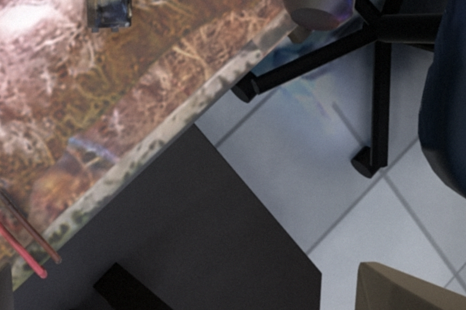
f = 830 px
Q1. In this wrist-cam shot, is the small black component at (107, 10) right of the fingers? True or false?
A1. false

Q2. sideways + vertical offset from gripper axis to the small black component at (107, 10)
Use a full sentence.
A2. To center the small black component at (107, 10) on the tool axis, the gripper moves 29mm to the left and 24mm down.

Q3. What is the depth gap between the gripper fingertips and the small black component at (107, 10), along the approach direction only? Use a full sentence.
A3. Counting only the direction the gripper points, the small black component at (107, 10) is ahead of the jaw tips by 287mm.

